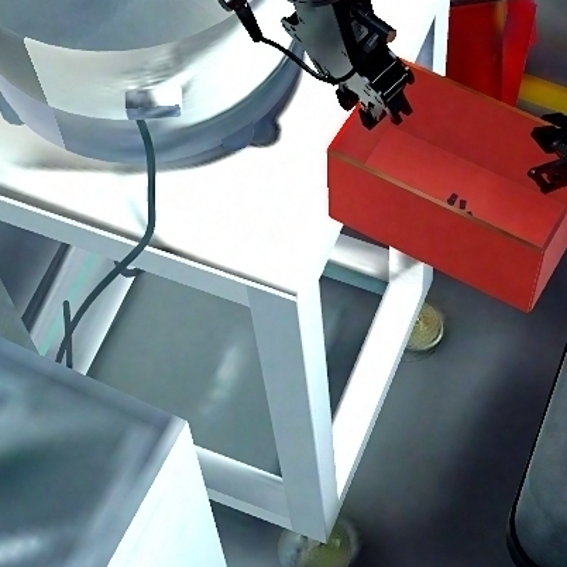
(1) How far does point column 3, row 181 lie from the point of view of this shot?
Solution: ~110.7 cm
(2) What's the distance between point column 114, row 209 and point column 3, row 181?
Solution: ~9.2 cm
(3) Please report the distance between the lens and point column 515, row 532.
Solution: ~157.9 cm
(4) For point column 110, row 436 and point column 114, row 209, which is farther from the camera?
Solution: point column 114, row 209
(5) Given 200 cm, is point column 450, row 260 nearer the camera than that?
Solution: yes
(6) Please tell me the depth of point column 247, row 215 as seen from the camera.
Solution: ~108.4 cm
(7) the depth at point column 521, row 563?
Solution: ~158.5 cm
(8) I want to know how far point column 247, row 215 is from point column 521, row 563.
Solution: ~67.8 cm
